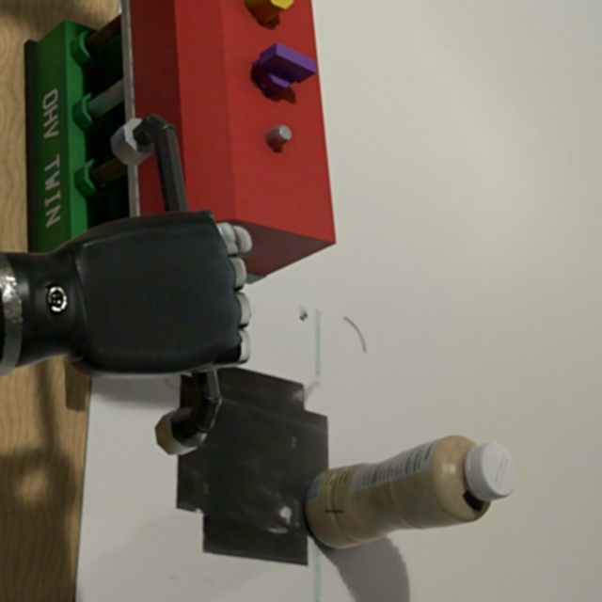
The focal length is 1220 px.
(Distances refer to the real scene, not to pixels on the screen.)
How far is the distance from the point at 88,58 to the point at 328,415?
36.0cm

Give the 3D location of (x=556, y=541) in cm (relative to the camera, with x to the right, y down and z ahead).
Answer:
(25.1, 23.6, 119.8)

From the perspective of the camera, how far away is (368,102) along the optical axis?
119.8 centimetres

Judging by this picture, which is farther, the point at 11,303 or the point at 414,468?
the point at 414,468

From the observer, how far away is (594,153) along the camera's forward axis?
1467 mm

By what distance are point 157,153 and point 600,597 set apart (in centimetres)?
74.7

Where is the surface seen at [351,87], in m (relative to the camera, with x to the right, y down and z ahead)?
(0.049, -0.207, 1.187)

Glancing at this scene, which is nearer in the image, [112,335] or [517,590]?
[112,335]

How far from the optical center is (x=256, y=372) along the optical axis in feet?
3.265

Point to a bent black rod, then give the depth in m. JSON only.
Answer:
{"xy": [128, 137], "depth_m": 0.725}

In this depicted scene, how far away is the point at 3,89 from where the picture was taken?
906 millimetres

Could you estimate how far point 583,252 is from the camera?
4.546 ft

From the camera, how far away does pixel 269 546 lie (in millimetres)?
951

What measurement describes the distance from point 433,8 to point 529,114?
171 millimetres

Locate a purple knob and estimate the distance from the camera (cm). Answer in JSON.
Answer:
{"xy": [274, 67], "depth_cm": 77.6}

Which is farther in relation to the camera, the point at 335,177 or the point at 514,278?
the point at 514,278

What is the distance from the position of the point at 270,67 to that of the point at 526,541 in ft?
1.945

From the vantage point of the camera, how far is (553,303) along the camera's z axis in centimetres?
131.5

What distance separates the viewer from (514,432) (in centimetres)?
120.4
